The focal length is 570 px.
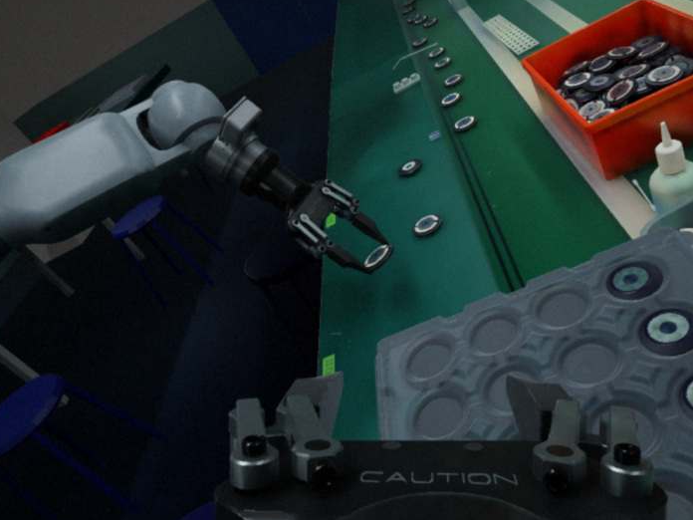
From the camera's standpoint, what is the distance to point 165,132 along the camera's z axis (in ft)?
2.307

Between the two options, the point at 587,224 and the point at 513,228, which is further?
the point at 513,228

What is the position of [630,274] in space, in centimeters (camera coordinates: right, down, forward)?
(23.5, 1.2, 45.0)

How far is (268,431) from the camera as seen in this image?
16.6 cm

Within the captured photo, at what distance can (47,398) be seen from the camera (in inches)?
72.36

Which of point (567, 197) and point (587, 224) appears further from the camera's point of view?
point (567, 197)

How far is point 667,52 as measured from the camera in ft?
2.701

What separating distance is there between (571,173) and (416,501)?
2.604ft

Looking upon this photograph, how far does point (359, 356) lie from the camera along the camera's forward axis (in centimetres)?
73.7

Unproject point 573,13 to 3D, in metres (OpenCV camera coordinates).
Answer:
(0.512, -0.557, 1.240)

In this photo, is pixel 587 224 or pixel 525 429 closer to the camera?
pixel 525 429

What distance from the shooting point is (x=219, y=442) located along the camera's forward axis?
1993mm

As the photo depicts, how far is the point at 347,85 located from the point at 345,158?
516 millimetres

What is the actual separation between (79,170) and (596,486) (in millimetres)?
672

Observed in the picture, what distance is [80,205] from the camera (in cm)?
66.2

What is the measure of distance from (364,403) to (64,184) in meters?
0.421

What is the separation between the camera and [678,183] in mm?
553
